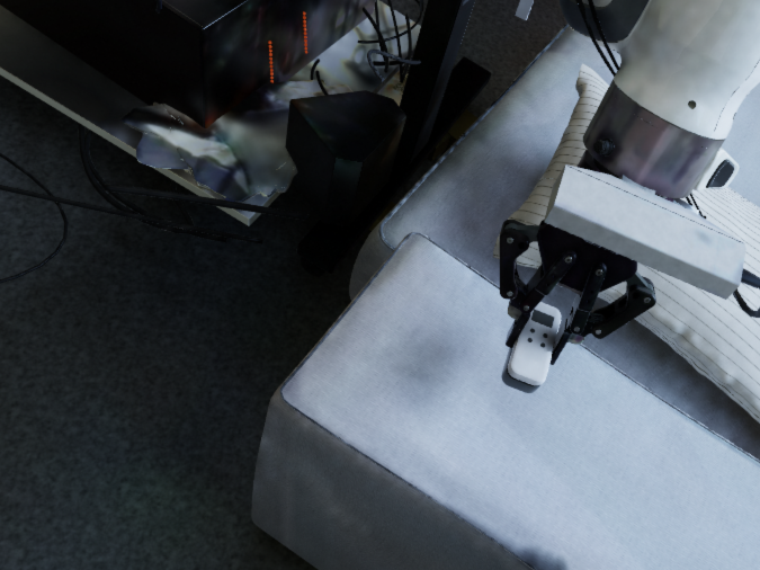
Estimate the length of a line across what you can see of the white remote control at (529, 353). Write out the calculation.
Physical size: about 8.1 cm
Endpoints: (519, 390), (544, 304)
Size in the image = sqrt((544 - 519)^2 + (390 - 304)^2) = 90 px
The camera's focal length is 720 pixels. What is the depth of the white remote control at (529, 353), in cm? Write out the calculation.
Distance from the camera = focal length * physical size / size in the image = 720 * 8.1 / 90 = 64.8 cm
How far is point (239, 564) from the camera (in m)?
1.00
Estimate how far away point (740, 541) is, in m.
0.66
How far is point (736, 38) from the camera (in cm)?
42.4
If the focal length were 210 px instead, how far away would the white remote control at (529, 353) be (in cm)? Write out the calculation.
Distance from the camera = focal length * physical size / size in the image = 210 * 8.1 / 90 = 18.9 cm
